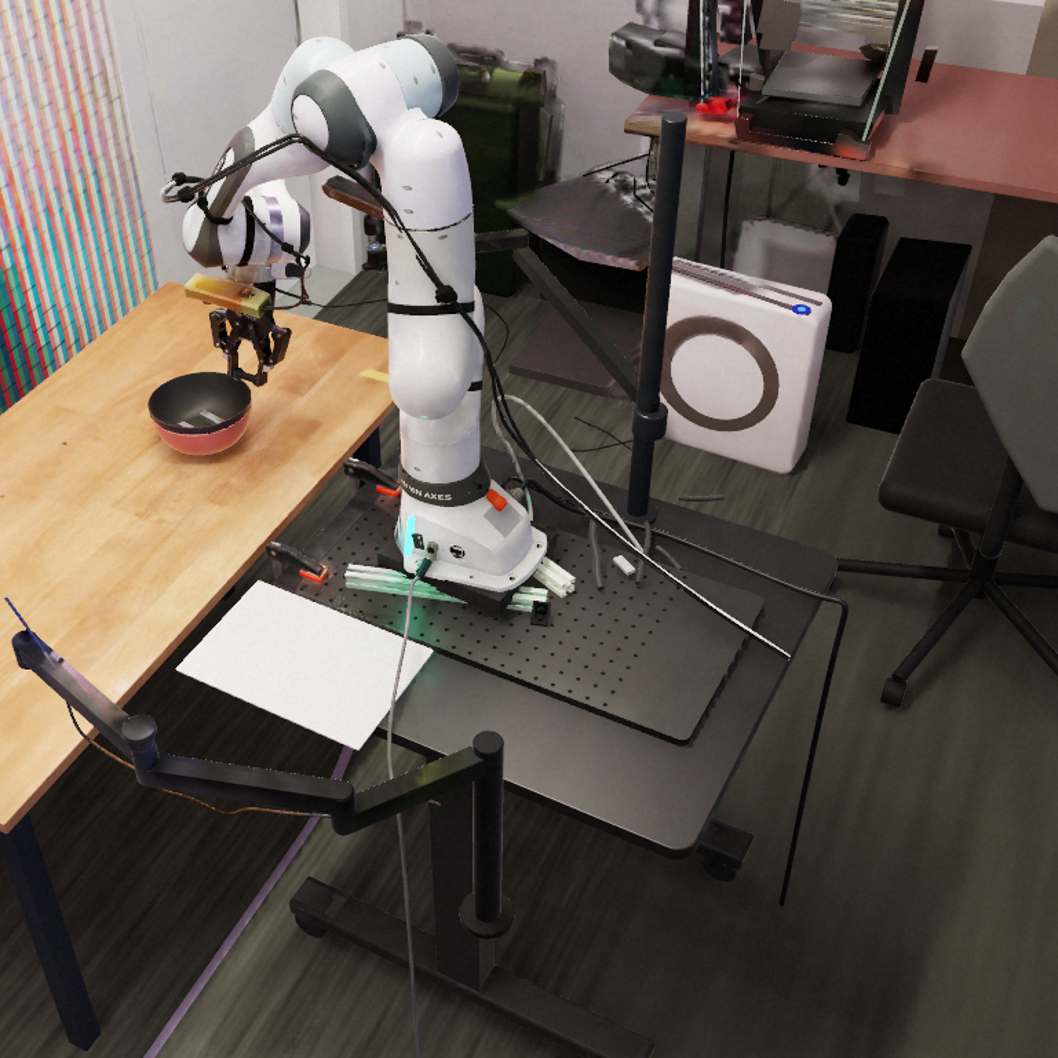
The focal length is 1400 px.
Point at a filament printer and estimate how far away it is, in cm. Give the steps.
Pixel: (794, 80)
Opposite edges: (619, 80), (906, 80)
Size in the image = 906 - 619 = 287 px
Actual size: about 64.7 cm
Distance from the camera = focal length * actual size / size in the image = 1400 * 64.7 / 287 = 315.6 cm
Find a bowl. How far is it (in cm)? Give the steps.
Pixel: (232, 398)
Opposite edges: (147, 403), (250, 403)
Size in the image = 250 - 147 = 103 px
Actual size: about 16.9 cm
Distance from the camera = focal length * actual size / size in the image = 1400 * 16.9 / 103 = 229.7 cm
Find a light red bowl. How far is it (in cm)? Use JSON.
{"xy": [236, 433], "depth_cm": 229.0}
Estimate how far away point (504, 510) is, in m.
1.968
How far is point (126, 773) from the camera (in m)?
2.771
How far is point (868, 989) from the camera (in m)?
2.345
